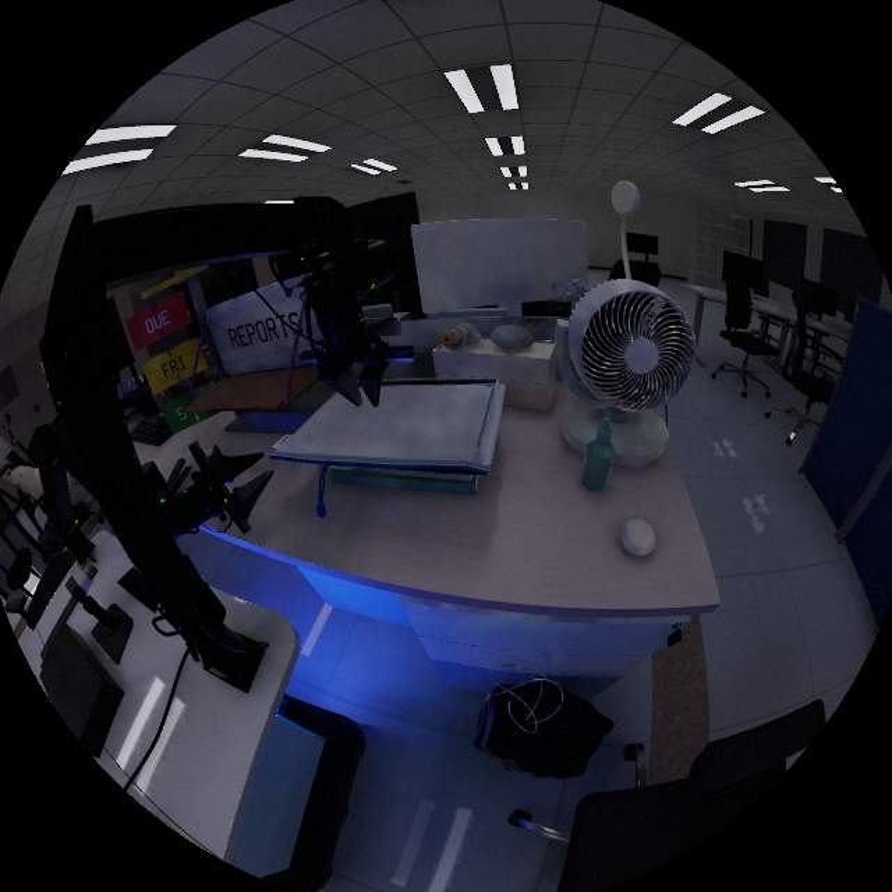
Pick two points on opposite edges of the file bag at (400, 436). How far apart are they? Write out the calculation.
Actual size ~ 29.2 cm
Endpoints: (300, 462), (501, 411)
Size in pixels = sqrt((501 - 300)**2 + (462 - 411)**2) = 207 px
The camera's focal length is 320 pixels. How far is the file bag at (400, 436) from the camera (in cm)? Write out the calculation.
Depth = focal length * actual size / size in pixels = 320 * 29.2 / 207 = 45.1 cm
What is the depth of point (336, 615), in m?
1.072
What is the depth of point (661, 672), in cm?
71.3
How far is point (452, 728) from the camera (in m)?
0.712
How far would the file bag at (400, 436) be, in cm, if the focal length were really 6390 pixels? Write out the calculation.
Depth = focal length * actual size / size in pixels = 6390 * 29.2 / 207 = 901.4 cm
